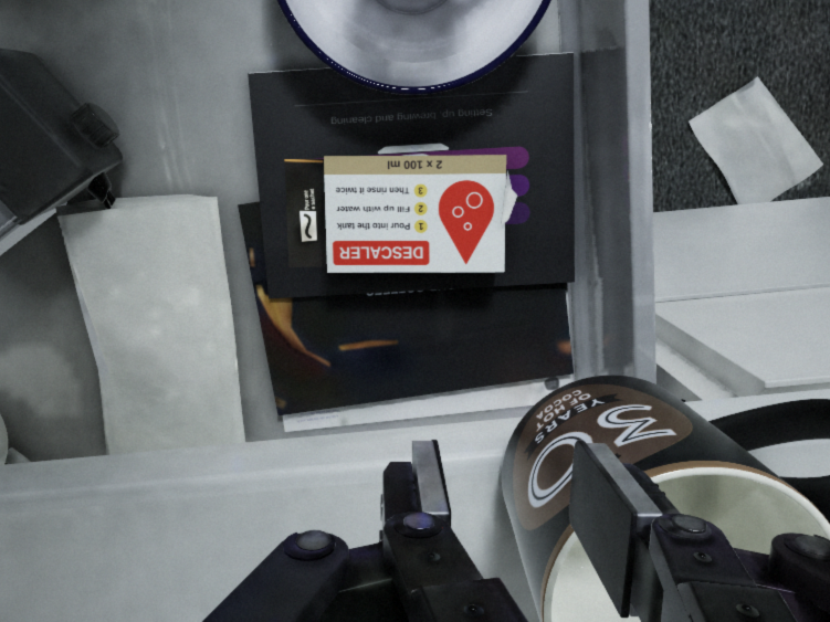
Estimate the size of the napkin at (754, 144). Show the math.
Physical span ≈ 18.8 cm
Edges: (724, 98), (785, 191)
Span in the image = √((785 - 724)² + (191 - 98)²) = 111 px
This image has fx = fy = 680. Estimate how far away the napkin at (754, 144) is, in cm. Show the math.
Depth = focal length × physical span / span in the image = 680 × 18.8 / 111 = 115.2 cm
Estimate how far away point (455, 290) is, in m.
0.467
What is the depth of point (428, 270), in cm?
42.6
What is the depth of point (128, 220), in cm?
43.5
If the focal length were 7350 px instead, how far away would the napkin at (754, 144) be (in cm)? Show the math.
Depth = focal length × physical span / span in the image = 7350 × 18.8 / 111 = 1244.9 cm
